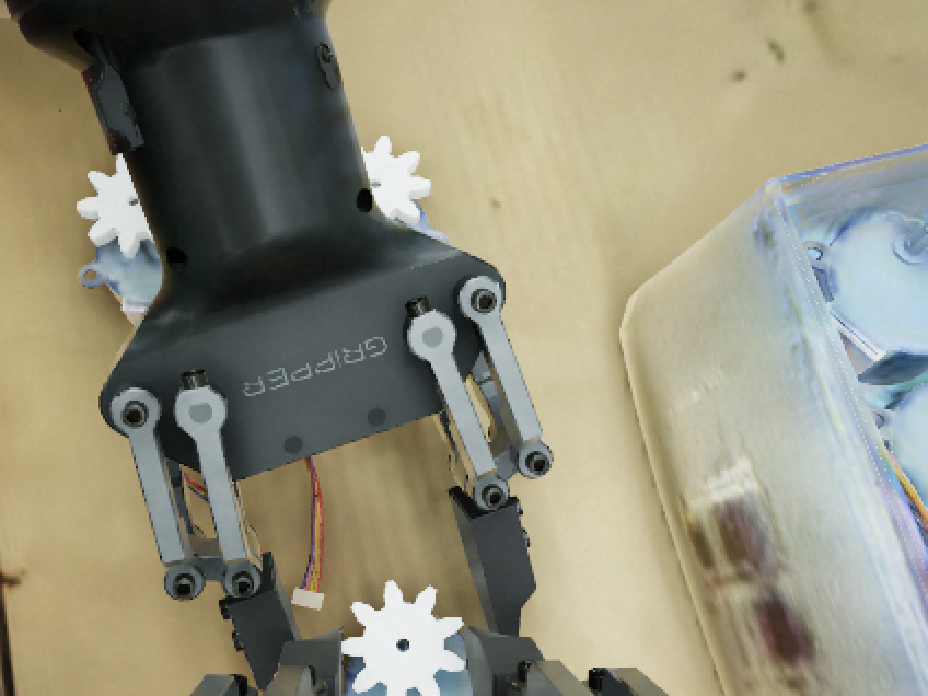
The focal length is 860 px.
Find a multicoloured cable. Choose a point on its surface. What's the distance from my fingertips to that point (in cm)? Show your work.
Where the fingertips would meet: pixel (401, 633), depth: about 23.0 cm
Multicoloured cable: pixel (316, 513), depth: about 25.6 cm
Ahead = object depth - fingertip depth = 25.6 - 23.0 = 2.6 cm
Right of the fingertips: about -2.5 cm
Down from the fingertips: about -2.9 cm
Distance = sqrt(ahead^2 + right^2 + down^2) = sqrt(2.6^2 + (-2.5)^2 + (-2.9)^2) = 4.6 cm
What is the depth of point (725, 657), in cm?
24.2
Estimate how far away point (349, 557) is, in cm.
25.8
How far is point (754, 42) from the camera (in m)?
0.31
